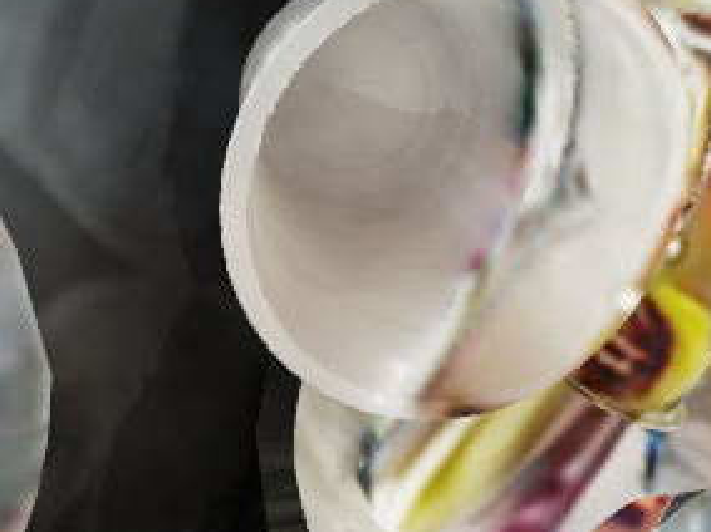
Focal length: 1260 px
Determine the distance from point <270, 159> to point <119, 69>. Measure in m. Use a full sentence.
Point <270, 159> and point <119, 69> sit about 0.058 m from each other.
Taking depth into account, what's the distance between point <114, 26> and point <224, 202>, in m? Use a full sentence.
The distance separating point <114, 26> and point <224, 202> is roughly 0.116 m.
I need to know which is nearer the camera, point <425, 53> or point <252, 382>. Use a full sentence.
Comparing point <425, 53> and point <252, 382>, the smaller distance from the camera belongs to point <425, 53>.
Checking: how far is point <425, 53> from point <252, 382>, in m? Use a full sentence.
The vector from point <425, 53> to point <252, 382> has a length of 0.160 m.
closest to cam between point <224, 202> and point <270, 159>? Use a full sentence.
Of point <224, 202> and point <270, 159>, the lower depth value goes to point <224, 202>.
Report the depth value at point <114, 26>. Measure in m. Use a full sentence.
Relative to the camera, point <114, 26> sits at a depth of 0.295 m.
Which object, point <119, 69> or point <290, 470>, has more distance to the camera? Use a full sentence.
Given point <119, 69> and point <290, 470>, the farther one from the lens is point <290, 470>.
